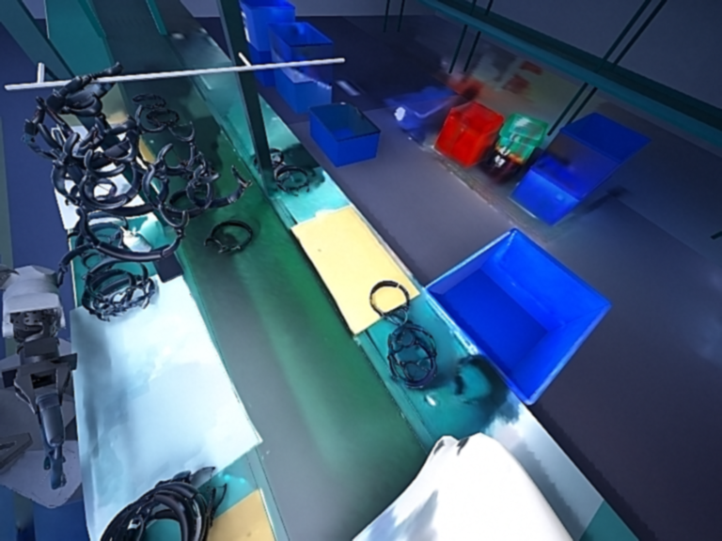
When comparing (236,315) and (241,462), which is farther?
(236,315)

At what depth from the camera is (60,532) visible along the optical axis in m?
1.057

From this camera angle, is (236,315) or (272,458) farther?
(236,315)

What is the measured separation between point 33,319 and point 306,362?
66.5cm

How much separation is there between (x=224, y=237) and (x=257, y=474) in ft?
2.813

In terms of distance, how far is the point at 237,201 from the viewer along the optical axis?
3.908 feet

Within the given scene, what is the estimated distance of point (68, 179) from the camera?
1.123m

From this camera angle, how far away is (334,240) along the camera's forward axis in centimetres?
111.3

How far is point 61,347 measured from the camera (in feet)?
3.629

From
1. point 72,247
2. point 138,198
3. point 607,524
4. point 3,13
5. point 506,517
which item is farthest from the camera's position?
point 138,198

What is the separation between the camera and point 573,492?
71.7cm

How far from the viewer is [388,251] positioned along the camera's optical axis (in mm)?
1126

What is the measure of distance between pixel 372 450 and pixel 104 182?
5.150 feet

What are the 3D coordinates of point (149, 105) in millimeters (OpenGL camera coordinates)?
(-1273, 995, -1501)

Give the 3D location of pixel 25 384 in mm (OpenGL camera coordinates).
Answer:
(-687, -234, -511)

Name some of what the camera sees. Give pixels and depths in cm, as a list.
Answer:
- cardboard sheet (341, 239): 112.4 cm

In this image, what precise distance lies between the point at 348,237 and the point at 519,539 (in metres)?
0.990

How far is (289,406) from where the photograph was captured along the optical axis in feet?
2.482
